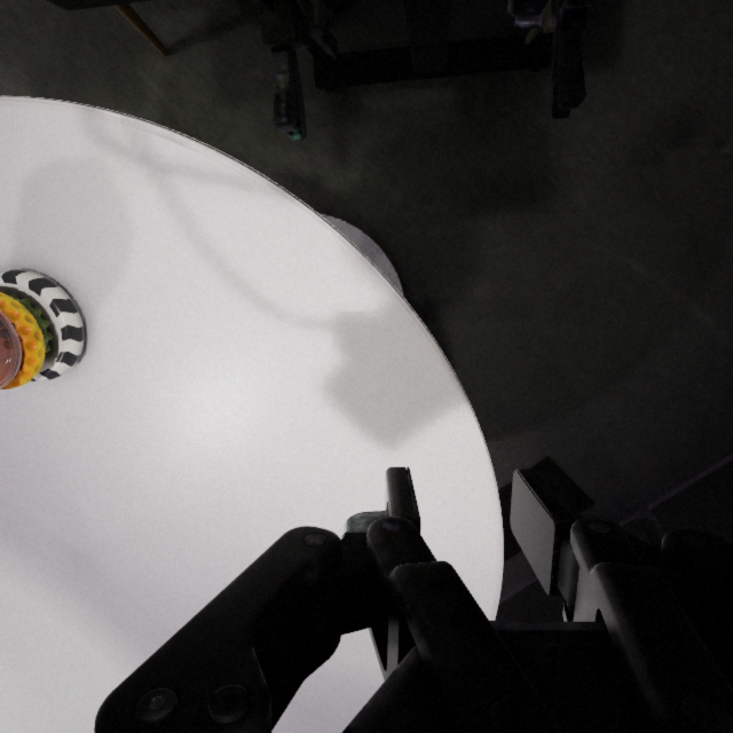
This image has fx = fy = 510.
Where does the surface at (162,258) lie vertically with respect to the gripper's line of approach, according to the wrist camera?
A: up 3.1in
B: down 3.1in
A
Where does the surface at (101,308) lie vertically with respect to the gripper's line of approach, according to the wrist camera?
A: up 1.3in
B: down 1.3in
A
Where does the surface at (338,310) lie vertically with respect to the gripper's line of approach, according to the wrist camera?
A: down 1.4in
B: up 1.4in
B
